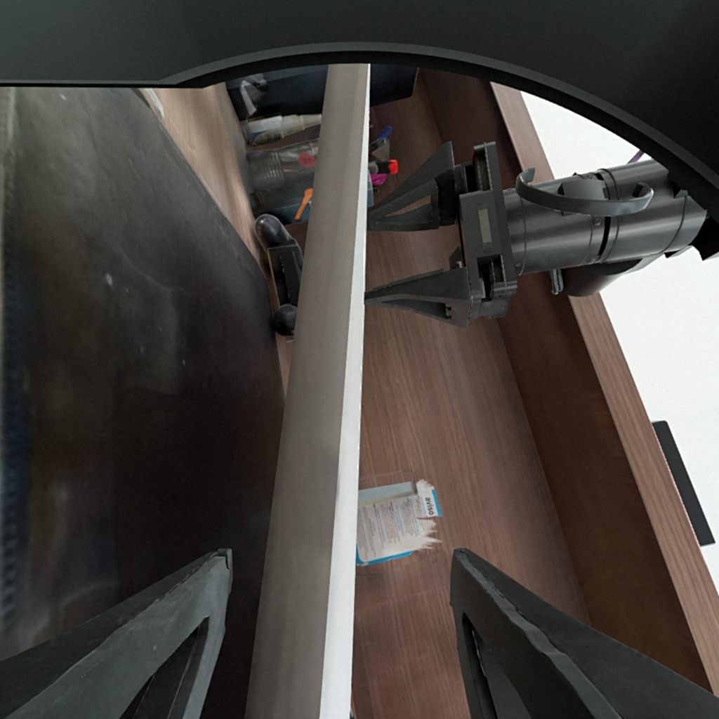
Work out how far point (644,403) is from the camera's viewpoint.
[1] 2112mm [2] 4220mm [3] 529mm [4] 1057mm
3
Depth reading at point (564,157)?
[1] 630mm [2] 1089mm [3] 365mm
1
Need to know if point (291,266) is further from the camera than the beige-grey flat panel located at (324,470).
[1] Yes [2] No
1
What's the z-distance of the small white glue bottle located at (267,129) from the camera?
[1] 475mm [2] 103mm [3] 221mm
1
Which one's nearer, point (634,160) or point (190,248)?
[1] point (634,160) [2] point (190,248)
2
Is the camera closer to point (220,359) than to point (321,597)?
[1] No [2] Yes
1
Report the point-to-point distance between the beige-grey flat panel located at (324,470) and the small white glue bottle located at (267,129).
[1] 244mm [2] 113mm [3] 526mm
3
